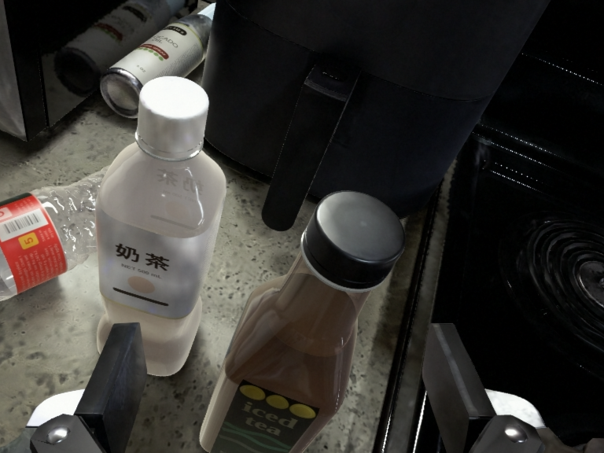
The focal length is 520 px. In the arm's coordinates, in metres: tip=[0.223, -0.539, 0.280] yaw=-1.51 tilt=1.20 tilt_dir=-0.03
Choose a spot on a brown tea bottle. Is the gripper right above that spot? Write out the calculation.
Brown tea bottle: at (294, 342)
Where the gripper would land: below the image
Error right in the image ≈ 0.021 m
Error up in the image ≈ 0.026 m
Image right, in the arm's axes = (cos(yaw), sin(yaw)) = (cos(-1.51), sin(-1.51)) = (0.061, -0.998)
Image up, in the arm's axes = (-sin(yaw), cos(yaw)) = (0.998, 0.061)
Move = error right · image right + error up · image up = 0.021 · (0.061, -0.998) + 0.026 · (0.998, 0.061) = (0.027, -0.019) m
Target = tip + move = (0.223, -0.539) + (0.027, -0.019) = (0.250, -0.558) m
Distance to move = √(0.027² + (-0.019)²) = 0.033 m
Lined up (within 0.02 m)? 0.033 ≥ 0.02, so no
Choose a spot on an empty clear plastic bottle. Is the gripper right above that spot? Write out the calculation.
Empty clear plastic bottle: at (47, 242)
Where the gripper would land: below the image
Error right in the image ≈ -0.125 m
Error up in the image ≈ 0.133 m
Image right, in the arm's axes = (cos(yaw), sin(yaw)) = (cos(-1.51), sin(-1.51)) = (0.061, -0.998)
Image up, in the arm's axes = (-sin(yaw), cos(yaw)) = (0.998, 0.061)
Move = error right · image right + error up · image up = -0.125 · (0.061, -0.998) + 0.133 · (0.998, 0.061) = (0.125, 0.133) m
Target = tip + move = (0.223, -0.539) + (0.125, 0.133) = (0.348, -0.406) m
Distance to move = √(0.125² + 0.133²) = 0.183 m
Lined up (within 0.02 m)? 0.183 ≥ 0.02, so no
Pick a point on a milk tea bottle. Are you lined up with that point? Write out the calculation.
Milk tea bottle: at (158, 282)
Where the gripper would land: below the image
Error right in the image ≈ -0.046 m
Error up in the image ≈ 0.071 m
Image right, in the arm's axes = (cos(yaw), sin(yaw)) = (cos(-1.51), sin(-1.51)) = (0.061, -0.998)
Image up, in the arm's axes = (-sin(yaw), cos(yaw)) = (0.998, 0.061)
Move = error right · image right + error up · image up = -0.046 · (0.061, -0.998) + 0.071 · (0.998, 0.061) = (0.068, 0.050) m
Target = tip + move = (0.223, -0.539) + (0.068, 0.050) = (0.291, -0.489) m
Distance to move = √(0.068² + 0.050²) = 0.084 m
Lined up (within 0.02 m)? 0.084 ≥ 0.02, so no
